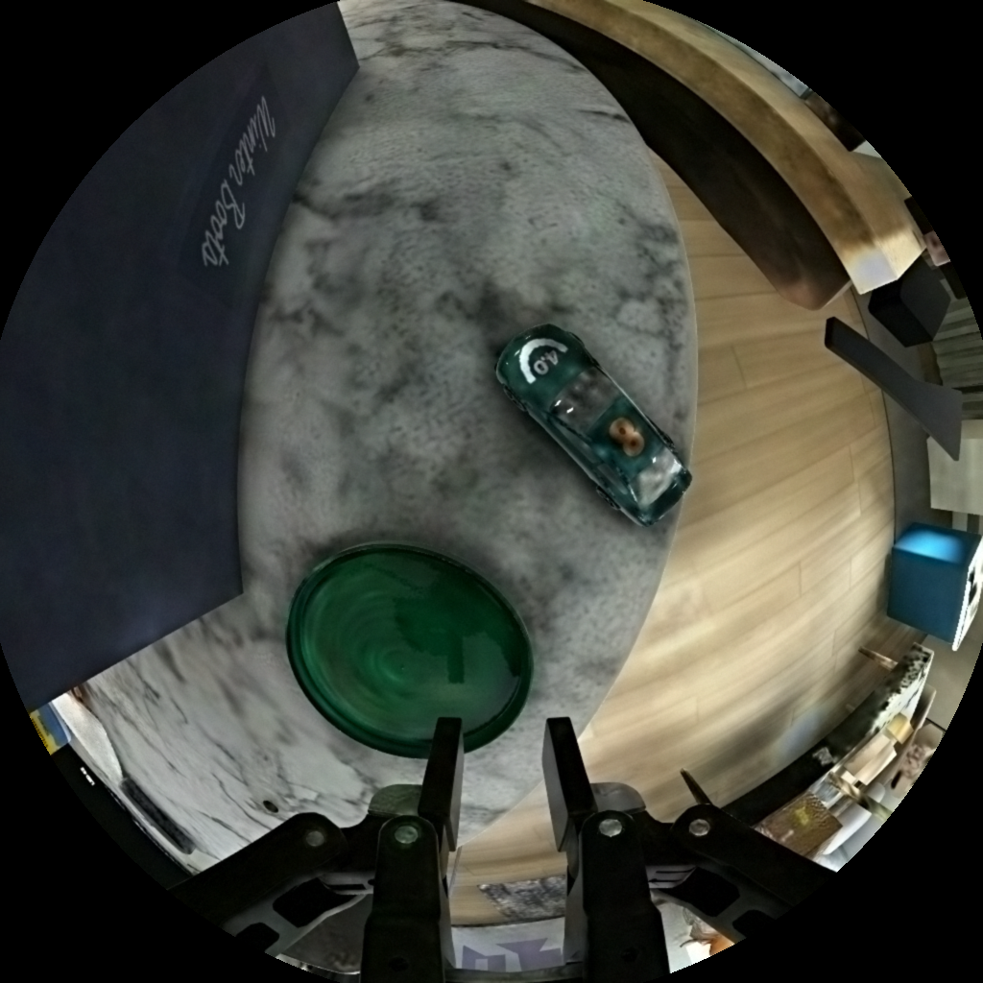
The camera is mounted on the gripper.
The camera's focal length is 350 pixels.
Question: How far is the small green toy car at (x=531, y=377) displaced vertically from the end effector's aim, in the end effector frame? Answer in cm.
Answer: up by 10.7

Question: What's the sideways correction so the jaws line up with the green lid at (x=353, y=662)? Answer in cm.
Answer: left by 5.3

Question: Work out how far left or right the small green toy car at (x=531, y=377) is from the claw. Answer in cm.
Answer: right by 0.8

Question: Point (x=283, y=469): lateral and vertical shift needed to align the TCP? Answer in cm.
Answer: left by 7.7; up by 8.1

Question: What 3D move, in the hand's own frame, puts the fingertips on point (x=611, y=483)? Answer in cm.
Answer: right by 3.1; up by 7.7; forward by 1.4

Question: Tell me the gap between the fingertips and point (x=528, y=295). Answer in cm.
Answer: 14.3

